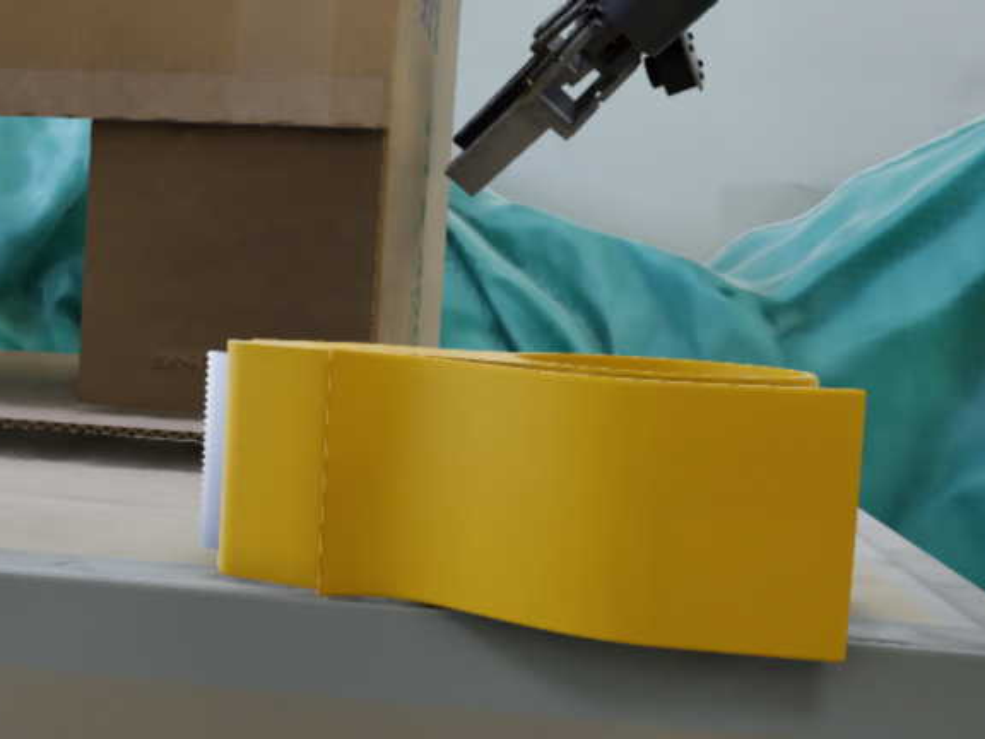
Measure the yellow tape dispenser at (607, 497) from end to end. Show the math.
Physical span ≈ 15.5 cm
Endpoints: (203, 463), (856, 519)
Span in pixels = √((856 - 203)² + (519 - 463)²) = 655 px
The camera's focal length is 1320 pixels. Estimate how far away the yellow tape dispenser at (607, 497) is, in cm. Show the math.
Depth = focal length × physical span / span in pixels = 1320 × 15.5 / 655 = 31.2 cm
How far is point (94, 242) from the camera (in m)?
0.643
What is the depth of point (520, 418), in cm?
28.9
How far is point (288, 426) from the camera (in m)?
0.319
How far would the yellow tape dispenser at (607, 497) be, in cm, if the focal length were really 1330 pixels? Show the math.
Depth = focal length × physical span / span in pixels = 1330 × 15.5 / 655 = 31.5 cm
